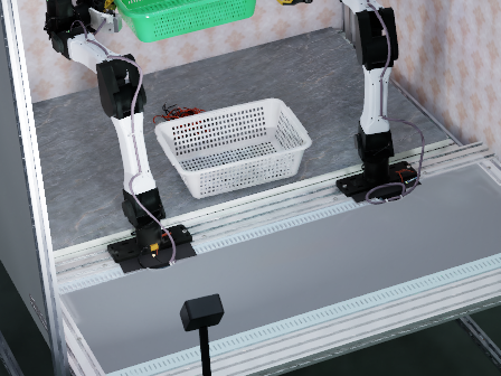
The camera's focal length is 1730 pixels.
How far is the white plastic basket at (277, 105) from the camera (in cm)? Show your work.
Physical size ≈ 35.6 cm
Opposite edges: (171, 162), (306, 130)
Size in pixels = √((306 − 171)² + (162 − 130)²) = 139 px
Depth = focal length × physical size / size in pixels = 1730 × 35.6 / 139 = 443.1 cm
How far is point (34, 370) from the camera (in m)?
5.06
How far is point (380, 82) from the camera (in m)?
4.14
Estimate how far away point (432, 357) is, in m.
5.00
